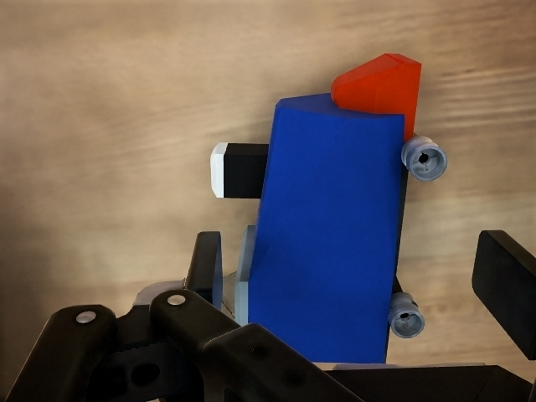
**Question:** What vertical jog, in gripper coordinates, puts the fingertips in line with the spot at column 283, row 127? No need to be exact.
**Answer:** 4 cm up

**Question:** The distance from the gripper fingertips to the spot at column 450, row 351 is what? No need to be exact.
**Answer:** Approx. 11 cm

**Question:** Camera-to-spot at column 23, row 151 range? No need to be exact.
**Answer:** Approx. 21 cm

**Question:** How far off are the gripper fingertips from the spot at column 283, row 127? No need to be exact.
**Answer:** Approx. 4 cm

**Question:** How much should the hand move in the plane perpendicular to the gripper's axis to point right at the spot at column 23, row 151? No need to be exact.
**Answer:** 12 cm to the left / 2 cm up

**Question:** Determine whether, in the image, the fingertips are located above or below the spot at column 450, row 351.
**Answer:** Above

